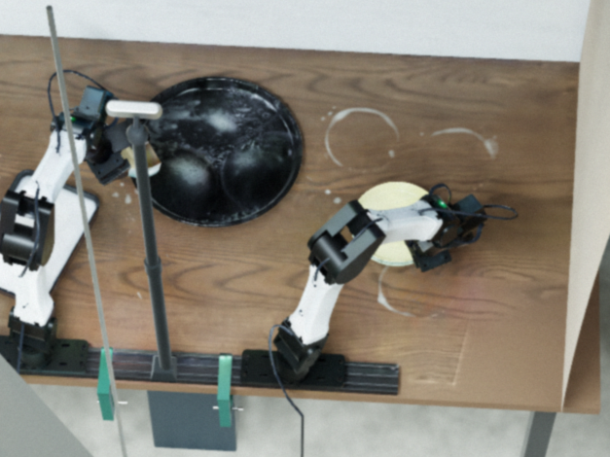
How far does pixel (55, 330) lie from the point of view of this shot?
A. 218 centimeters
B. 116 centimeters
C. 407 centimeters
C. 407 centimeters
Please tell me the depth of pixel (4, 183) as seen from the camera.
A. 717 centimeters
B. 1179 centimeters
C. 436 centimeters
C. 436 centimeters
Depth of pixel (514, 163) from the viewer?
A. 439 centimeters
B. 859 centimeters
A. 439 centimeters
How far does pixel (514, 379) lie from the point of view of this shot?
A. 415 centimeters
B. 620 centimeters
C. 278 centimeters
A. 415 centimeters
How far off is pixel (554, 184) from whoever took this picture?
A. 1411 centimeters
B. 785 centimeters
C. 437 centimeters
C. 437 centimeters
